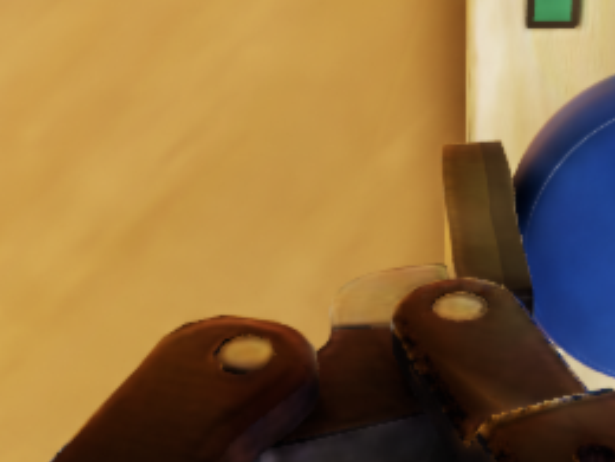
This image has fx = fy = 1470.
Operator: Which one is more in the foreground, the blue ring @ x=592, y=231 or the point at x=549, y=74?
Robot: the blue ring @ x=592, y=231
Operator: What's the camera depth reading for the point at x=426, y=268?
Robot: about 145 millimeters
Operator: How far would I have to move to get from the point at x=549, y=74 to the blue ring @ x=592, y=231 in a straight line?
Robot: about 55 millimeters
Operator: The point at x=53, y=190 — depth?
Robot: about 233 millimeters
